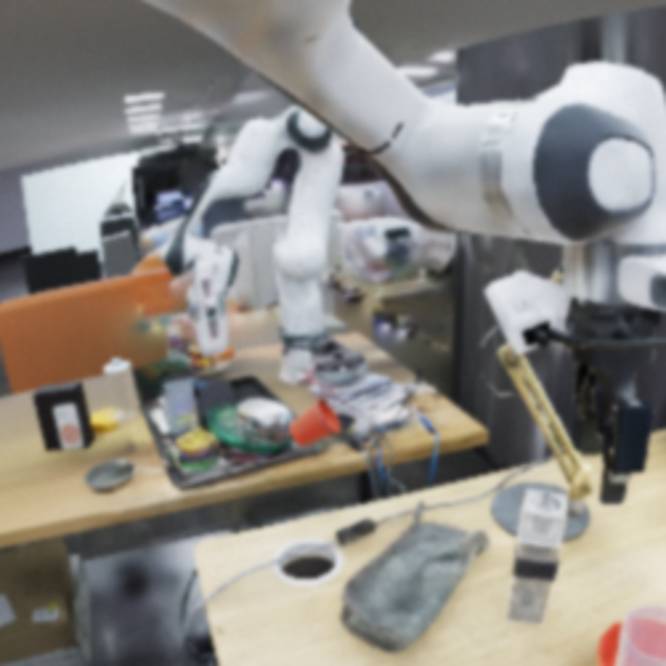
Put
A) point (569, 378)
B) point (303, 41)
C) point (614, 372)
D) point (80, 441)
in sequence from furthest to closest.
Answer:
point (569, 378) → point (80, 441) → point (614, 372) → point (303, 41)

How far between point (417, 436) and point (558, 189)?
36.55 inches

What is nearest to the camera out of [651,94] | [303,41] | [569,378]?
[303,41]

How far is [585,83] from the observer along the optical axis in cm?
33.4

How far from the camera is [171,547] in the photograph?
1.856 m

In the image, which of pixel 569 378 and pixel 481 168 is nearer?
pixel 481 168

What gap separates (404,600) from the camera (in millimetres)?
584

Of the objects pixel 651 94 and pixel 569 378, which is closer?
pixel 651 94

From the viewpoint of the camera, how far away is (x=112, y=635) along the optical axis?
1.440 m

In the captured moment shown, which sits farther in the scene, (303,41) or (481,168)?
(481,168)

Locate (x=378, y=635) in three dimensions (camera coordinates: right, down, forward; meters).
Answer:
(0.047, 0.320, 0.545)

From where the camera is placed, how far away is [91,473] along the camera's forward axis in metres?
1.065

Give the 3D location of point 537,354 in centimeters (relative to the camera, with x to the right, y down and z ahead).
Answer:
(75.7, 6.1, 203.6)

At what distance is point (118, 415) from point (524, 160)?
120.6 cm

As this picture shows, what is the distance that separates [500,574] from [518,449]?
1.673 meters

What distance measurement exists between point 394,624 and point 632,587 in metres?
0.311

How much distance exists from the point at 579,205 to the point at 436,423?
97.5 centimetres

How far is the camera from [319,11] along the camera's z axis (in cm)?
23.6

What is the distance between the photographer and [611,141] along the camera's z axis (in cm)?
29.9

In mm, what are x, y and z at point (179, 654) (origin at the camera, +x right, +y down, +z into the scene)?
(-448, 876, 1373)

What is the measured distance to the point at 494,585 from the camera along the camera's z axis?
0.616 meters

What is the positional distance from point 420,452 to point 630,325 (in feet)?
2.632

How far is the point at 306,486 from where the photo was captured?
7.534 feet
